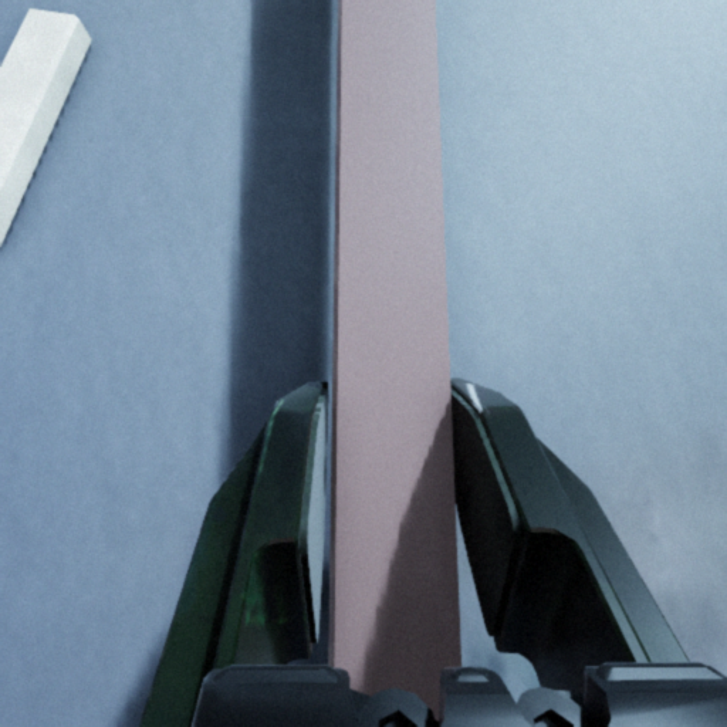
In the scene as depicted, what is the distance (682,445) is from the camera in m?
0.141

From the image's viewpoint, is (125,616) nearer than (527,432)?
No

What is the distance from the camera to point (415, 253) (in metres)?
0.103

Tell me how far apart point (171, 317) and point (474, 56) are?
0.155 meters

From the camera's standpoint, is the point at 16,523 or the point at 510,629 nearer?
the point at 510,629

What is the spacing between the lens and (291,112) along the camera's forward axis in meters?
0.174

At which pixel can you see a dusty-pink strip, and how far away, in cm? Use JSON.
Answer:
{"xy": [391, 527], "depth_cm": 8.8}

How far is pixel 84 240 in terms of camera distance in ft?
0.524

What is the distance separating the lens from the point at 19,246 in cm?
15.9

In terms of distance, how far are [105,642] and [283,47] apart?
214mm

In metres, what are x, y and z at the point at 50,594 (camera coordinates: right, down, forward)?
(-0.089, 0.065, 0.130)

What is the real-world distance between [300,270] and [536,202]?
0.087 metres

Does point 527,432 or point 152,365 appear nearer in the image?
point 527,432

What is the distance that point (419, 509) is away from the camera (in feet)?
0.292

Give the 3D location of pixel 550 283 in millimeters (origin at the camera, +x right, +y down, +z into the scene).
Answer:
(63, -27, 155)

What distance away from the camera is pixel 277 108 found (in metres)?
0.175

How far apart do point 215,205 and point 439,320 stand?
4.16 inches

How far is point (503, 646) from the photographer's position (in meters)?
0.070
